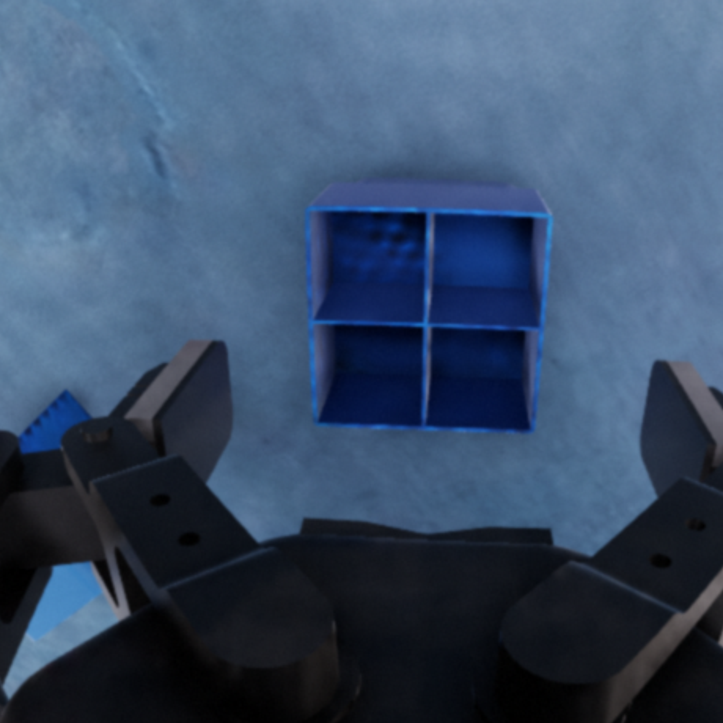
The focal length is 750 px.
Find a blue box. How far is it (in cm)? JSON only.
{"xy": [418, 271], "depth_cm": 23.0}
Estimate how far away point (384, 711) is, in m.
0.064
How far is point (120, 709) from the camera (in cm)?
6.1
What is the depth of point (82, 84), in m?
0.220
